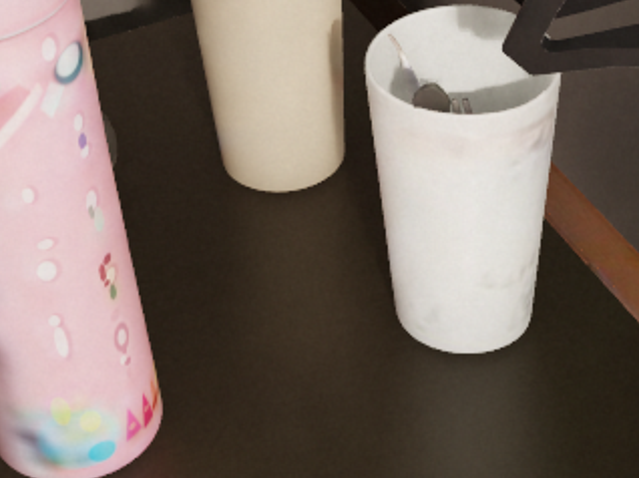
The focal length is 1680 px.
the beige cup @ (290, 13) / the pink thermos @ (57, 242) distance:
7.0 inches
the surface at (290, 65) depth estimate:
28.0 inches
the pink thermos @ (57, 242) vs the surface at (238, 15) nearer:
The pink thermos @ (57, 242)
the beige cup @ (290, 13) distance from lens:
27.4 inches
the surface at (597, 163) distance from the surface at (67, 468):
26.8 inches
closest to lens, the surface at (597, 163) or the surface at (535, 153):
The surface at (535, 153)
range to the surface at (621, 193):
49.4 inches
